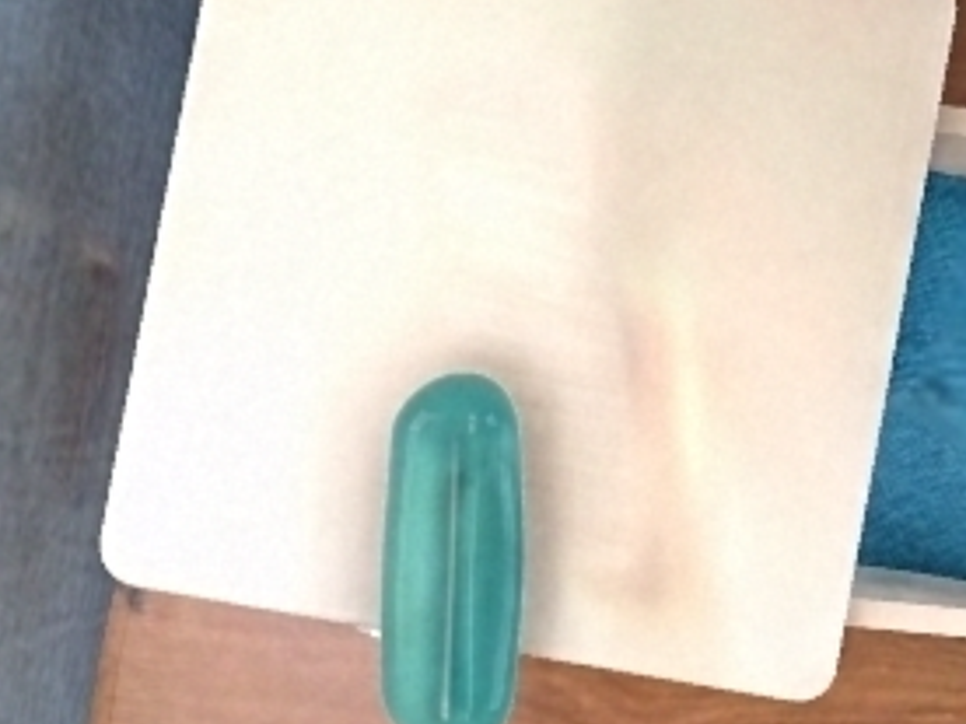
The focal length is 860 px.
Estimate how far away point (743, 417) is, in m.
0.17
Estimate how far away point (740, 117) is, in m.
0.17
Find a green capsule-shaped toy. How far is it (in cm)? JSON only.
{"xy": [474, 487], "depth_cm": 14.2}
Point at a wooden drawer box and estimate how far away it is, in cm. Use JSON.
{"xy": [565, 232], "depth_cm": 16.9}
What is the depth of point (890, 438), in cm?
21.9
